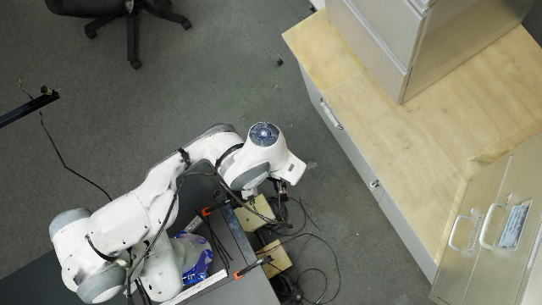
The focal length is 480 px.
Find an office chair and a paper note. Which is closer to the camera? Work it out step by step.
Office chair: at (74, 9), depth ~ 234.5 cm
Paper note: at (515, 227), depth ~ 79.8 cm
Comparison: 79.8 < 234.5
Closer to the camera: paper note
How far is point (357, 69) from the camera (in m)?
1.578
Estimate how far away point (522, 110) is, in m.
1.459
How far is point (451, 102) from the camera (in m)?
1.502
